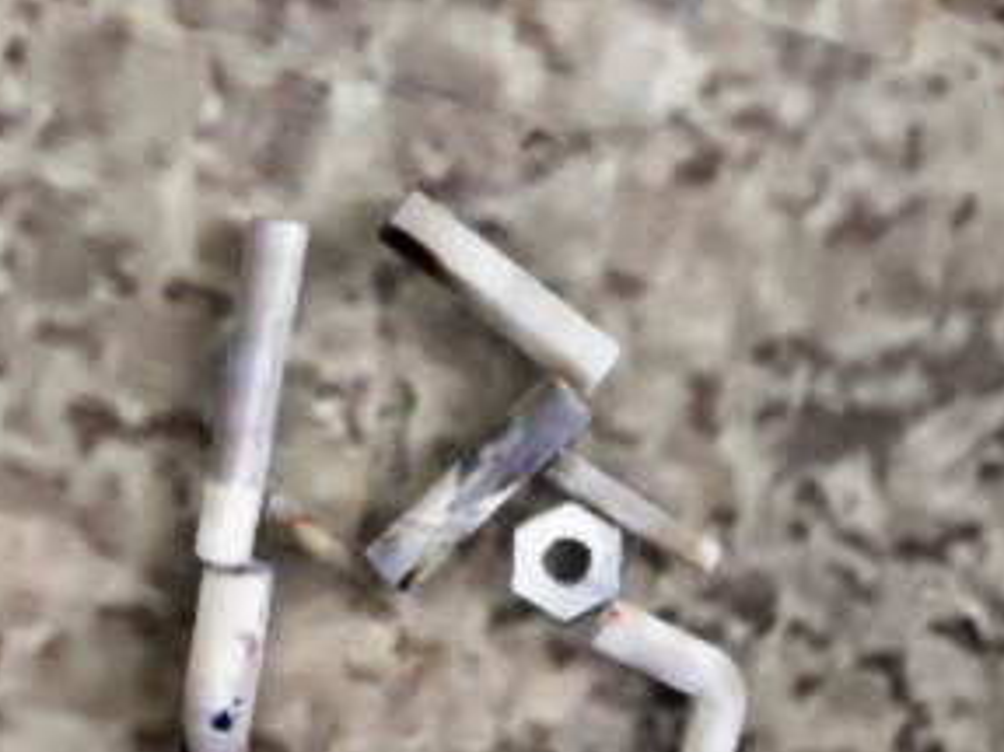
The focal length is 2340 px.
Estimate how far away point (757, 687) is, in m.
0.28
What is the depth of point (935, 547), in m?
0.28
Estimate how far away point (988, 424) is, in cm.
27.2
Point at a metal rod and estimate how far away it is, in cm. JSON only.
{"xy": [533, 309], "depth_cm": 26.2}
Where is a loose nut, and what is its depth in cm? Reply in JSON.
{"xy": [603, 540], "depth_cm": 26.9}
